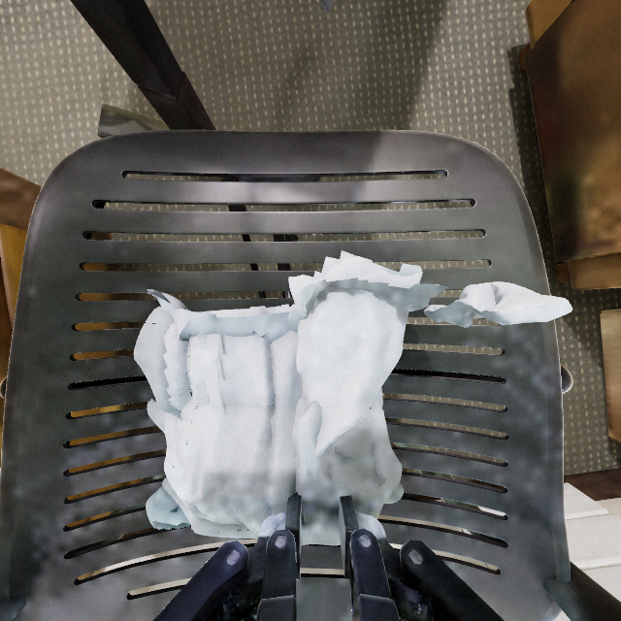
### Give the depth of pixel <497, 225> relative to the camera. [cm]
~17.5 cm.

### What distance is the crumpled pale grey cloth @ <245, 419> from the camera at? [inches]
~5.5 in.

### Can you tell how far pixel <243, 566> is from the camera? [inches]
~3.1 in.

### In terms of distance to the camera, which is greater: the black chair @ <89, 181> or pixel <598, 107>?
Pixel <598, 107>.

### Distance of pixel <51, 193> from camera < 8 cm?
No.

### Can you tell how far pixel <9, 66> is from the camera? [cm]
~63.0 cm.

